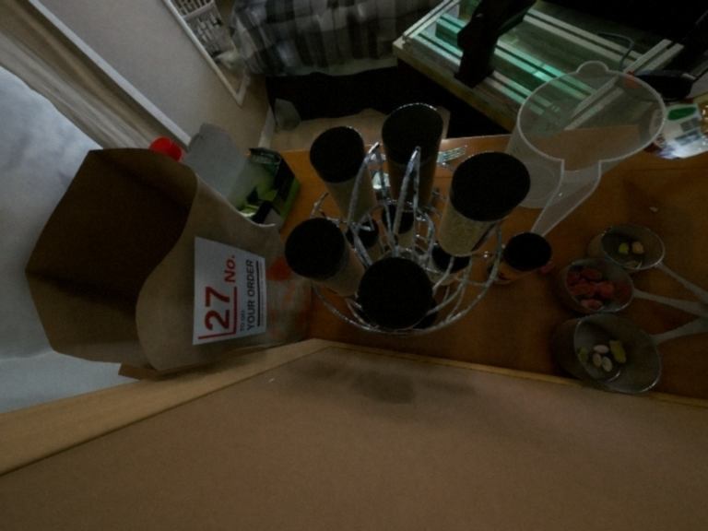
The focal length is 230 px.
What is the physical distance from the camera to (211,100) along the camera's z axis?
128.4 centimetres

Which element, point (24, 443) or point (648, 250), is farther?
point (648, 250)

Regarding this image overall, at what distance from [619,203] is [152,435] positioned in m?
0.545

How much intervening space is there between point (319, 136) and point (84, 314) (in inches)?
8.44

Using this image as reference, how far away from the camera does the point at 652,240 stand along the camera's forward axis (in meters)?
0.291

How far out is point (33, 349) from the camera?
0.613ft

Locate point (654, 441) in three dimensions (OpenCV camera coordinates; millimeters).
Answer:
(176, 103, 133)

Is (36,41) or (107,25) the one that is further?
(107,25)

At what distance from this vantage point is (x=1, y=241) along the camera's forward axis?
0.457 feet

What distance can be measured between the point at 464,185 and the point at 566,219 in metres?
0.316

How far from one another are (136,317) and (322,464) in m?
0.125

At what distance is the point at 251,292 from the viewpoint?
0.627 feet

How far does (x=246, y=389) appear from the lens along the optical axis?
0.458ft

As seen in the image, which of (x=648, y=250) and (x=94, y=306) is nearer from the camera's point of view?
(x=94, y=306)

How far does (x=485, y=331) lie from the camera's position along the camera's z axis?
0.325 m

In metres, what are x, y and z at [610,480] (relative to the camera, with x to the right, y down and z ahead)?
(0.103, 0.086, 0.091)

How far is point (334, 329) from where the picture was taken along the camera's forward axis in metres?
0.374
